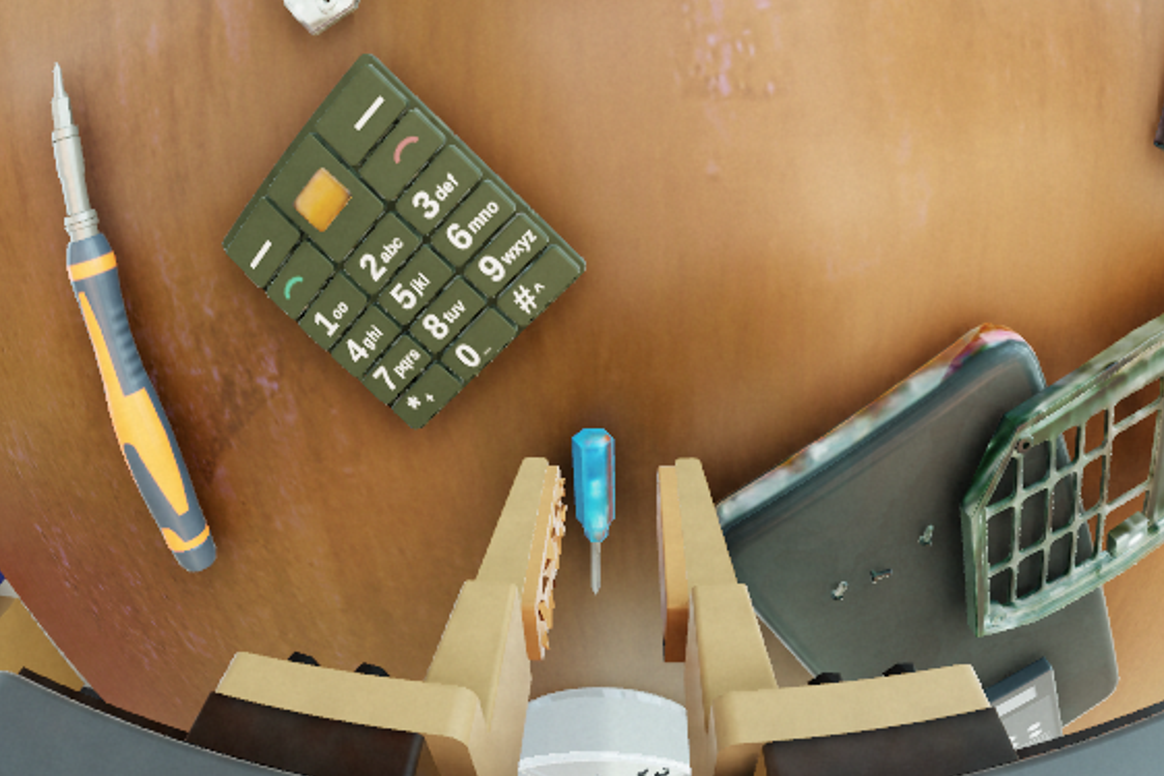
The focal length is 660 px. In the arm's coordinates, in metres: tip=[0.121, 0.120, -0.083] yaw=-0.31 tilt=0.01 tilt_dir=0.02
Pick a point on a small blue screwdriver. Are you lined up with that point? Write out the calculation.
Small blue screwdriver: at (589, 458)
Going straight down, the gripper lands at: (612, 463)
Error right in the image ≈ -0.004 m
Error up in the image ≈ 0.003 m
Image right, in the arm's axes = (cos(yaw), sin(yaw)) = (cos(-0.31), sin(-0.31)) = (0.952, -0.305)
Image up, in the arm's axes = (-sin(yaw), cos(yaw)) = (0.305, 0.952)
Move = error right × image right + error up × image up = -0.004 × (0.952, -0.305) + 0.003 × (0.305, 0.952) = (-0.003, 0.004) m
Target = tip + move = (0.121, 0.120) + (-0.003, 0.004) = (0.118, 0.124) m
Length of the move = √((-0.003)² + 0.004²) = 0.005 m
Lined up (within 0.02 m)? 0.005 < 0.02, so yes
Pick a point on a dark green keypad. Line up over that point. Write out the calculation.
Dark green keypad: at (382, 191)
Going straight down, the gripper lands at: (612, 463)
Error right in the image ≈ -0.039 m
Error up in the image ≈ 0.053 m
Image right, in the arm's axes = (cos(yaw), sin(yaw)) = (cos(-0.31), sin(-0.31)) = (0.952, -0.305)
Image up, in the arm's axes = (-sin(yaw), cos(yaw)) = (0.305, 0.952)
Move = error right × image right + error up × image up = -0.039 × (0.952, -0.305) + 0.053 × (0.305, 0.952) = (-0.021, 0.062) m
Target = tip + move = (0.121, 0.120) + (-0.021, 0.062) = (0.100, 0.182) m
Length of the move = √((-0.021)² + 0.062²) = 0.065 m
Already lined up (within 0.02 m)? 0.065 ≥ 0.02, so no
